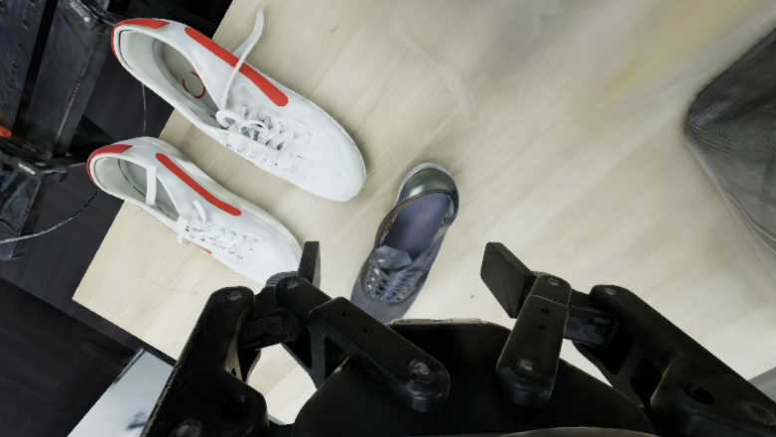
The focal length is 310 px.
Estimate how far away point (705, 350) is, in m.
0.086
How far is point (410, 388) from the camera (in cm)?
6.7
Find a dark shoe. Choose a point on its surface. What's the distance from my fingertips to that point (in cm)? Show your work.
Where the fingertips would meet: pixel (400, 246), depth: about 17.1 cm
Dark shoe: pixel (392, 289), depth: about 34.2 cm
Ahead = object depth - fingertip depth = 34.2 - 17.1 = 17.1 cm
Right of the fingertips: about 1.1 cm
Down from the fingertips: about 5.2 cm
Straight-line distance = sqrt(ahead^2 + right^2 + down^2) = sqrt(17.1^2 + 1.1^2 + 5.2^2) = 17.9 cm
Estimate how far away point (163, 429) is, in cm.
6.1
